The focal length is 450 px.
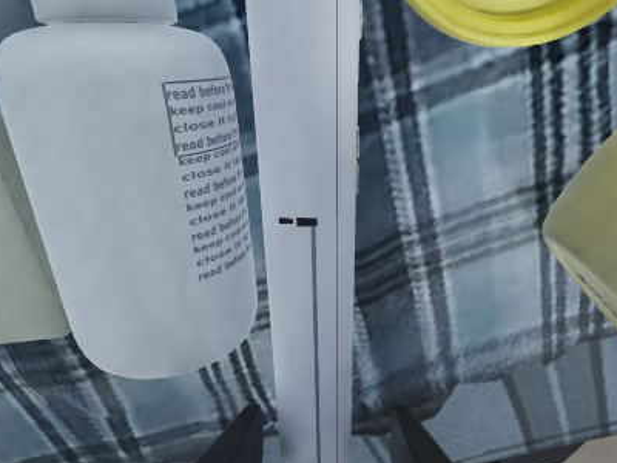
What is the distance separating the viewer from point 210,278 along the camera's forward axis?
0.09 metres

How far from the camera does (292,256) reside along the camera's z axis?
0.08 m

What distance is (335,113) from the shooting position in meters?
0.07

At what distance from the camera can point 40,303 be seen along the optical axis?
0.10 m

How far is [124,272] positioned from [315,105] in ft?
0.14

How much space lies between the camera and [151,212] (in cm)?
7.6

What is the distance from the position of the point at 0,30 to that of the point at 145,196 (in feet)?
0.14

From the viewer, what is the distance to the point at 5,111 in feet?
0.25

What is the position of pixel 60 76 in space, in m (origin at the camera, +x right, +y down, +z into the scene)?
(-0.035, -0.022, 0.069)

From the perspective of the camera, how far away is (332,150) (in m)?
0.07

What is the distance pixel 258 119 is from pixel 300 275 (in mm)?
26

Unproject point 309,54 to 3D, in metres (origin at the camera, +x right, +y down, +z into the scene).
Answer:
(0.000, -0.024, 0.064)

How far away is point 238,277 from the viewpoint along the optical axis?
0.301 feet

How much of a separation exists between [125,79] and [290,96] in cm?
2.5

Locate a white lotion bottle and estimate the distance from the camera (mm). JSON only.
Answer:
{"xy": [167, 270], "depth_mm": 80}
